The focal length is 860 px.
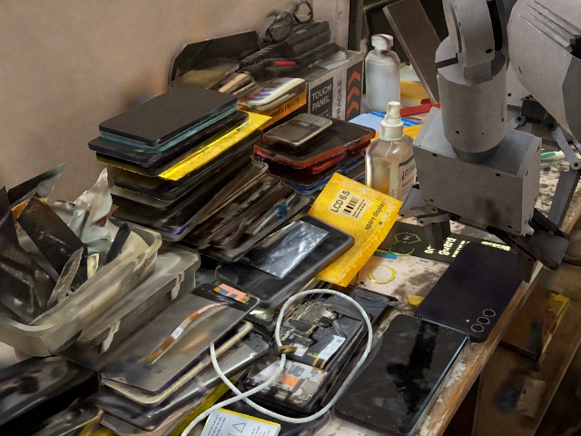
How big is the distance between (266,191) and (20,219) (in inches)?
11.84

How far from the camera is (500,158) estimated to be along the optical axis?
2.120ft

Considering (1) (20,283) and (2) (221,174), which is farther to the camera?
(2) (221,174)

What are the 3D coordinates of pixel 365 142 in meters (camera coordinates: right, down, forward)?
(0.094, -0.095, 1.077)

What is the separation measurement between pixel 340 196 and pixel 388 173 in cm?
6.2

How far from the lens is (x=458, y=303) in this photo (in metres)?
0.828

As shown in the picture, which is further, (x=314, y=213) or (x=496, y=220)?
(x=314, y=213)

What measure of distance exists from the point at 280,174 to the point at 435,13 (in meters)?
0.564

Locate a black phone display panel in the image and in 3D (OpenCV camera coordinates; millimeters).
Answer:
(391, 378), at (86, 137, 732)

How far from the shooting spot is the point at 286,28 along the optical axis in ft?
3.799

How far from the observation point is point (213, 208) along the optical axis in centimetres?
85.1

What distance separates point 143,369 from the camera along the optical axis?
0.686 m

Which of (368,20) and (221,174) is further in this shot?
(368,20)

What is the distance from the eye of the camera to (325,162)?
40.23 inches

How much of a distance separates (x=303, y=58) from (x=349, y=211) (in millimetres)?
319

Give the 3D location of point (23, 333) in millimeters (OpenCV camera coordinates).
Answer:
(-199, 86, 636)

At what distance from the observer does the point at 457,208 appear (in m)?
0.725

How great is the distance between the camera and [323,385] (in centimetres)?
71.0
